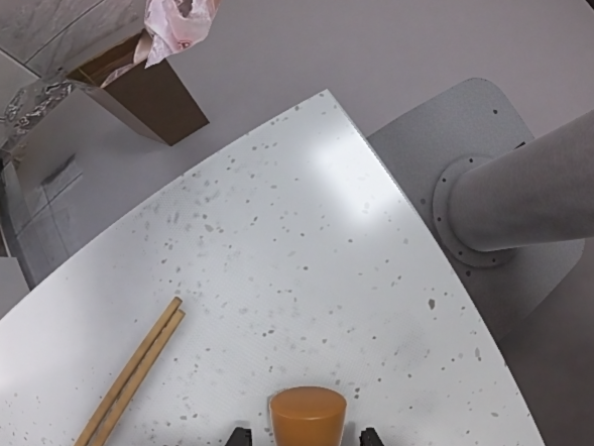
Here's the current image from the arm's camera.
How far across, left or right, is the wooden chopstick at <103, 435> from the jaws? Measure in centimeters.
11.5cm to the left.
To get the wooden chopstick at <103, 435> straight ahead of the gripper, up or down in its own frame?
Down.
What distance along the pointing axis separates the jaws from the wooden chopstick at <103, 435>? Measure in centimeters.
1.7cm.
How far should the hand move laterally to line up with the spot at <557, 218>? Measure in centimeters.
33.2cm to the right.
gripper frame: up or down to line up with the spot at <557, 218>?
Up.
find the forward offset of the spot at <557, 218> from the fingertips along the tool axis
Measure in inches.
9.0in.
